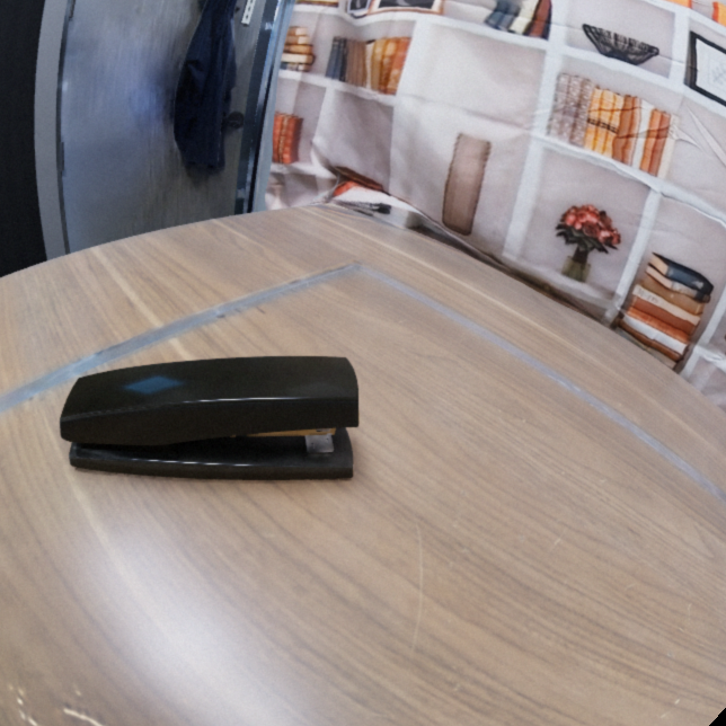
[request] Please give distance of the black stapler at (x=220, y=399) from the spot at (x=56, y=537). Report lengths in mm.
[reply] roughly 112 mm
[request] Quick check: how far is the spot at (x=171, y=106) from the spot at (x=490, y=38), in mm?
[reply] roughly 1446 mm
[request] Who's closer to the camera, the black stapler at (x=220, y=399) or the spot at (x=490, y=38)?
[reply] the black stapler at (x=220, y=399)
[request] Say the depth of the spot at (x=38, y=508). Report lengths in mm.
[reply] roughly 118 mm
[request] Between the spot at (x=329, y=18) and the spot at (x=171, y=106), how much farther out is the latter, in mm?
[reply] roughly 679 mm
